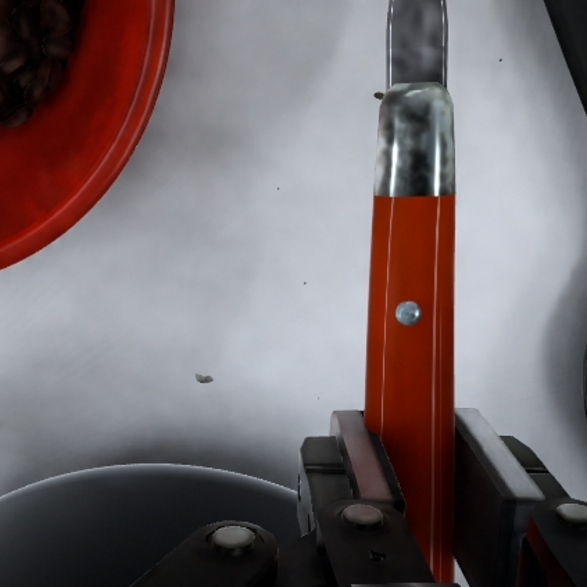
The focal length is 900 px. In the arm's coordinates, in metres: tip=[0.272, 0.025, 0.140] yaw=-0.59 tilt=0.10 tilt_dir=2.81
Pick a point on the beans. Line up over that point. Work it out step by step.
Beans: at (29, 27)
Where the gripper would land: (351, 259)
Gap right in the image ≈ -0.102 m
Gap up in the image ≈ 0.074 m
Image right, in the arm's axes = (cos(yaw), sin(yaw)) = (cos(-0.59), sin(-0.59)) = (0.831, -0.556)
Image up, in the arm's axes = (-sin(yaw), cos(yaw)) = (0.556, 0.831)
Move = gap right × image right + gap up × image up = -0.102 × (0.831, -0.556) + 0.074 × (0.556, 0.831) = (-0.044, 0.118) m
Goal = tip + move = (0.272, 0.025) + (-0.044, 0.118) = (0.228, 0.143) m
Length of the move = √((-0.044)² + 0.118²) = 0.126 m
Lined up before the move (within 0.02 m)? 0.126 ≥ 0.02, so no
